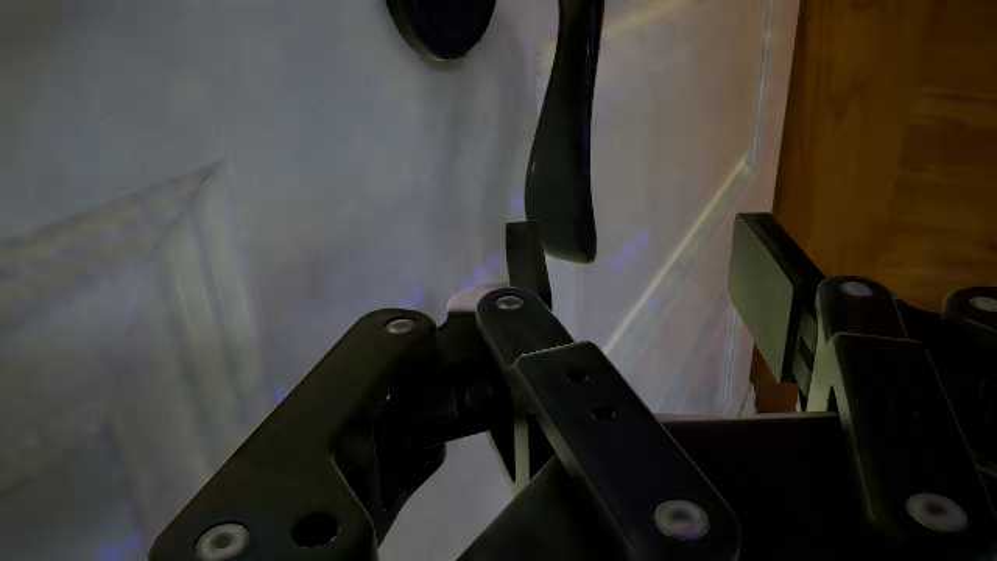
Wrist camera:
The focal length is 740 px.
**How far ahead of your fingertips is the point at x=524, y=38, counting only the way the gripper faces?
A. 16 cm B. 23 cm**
A. 16 cm

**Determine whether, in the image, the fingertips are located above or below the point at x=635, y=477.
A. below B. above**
B. above

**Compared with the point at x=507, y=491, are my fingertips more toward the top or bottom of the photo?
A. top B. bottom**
A. top

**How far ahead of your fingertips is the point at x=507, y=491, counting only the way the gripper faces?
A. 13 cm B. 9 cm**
A. 13 cm

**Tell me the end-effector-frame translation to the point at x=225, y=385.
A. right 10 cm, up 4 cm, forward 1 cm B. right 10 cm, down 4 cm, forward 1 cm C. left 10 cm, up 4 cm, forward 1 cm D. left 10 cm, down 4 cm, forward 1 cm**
D. left 10 cm, down 4 cm, forward 1 cm

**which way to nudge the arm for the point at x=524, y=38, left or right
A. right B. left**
B. left

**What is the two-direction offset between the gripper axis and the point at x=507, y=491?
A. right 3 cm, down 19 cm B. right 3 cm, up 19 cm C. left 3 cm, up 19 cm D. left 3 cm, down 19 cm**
D. left 3 cm, down 19 cm

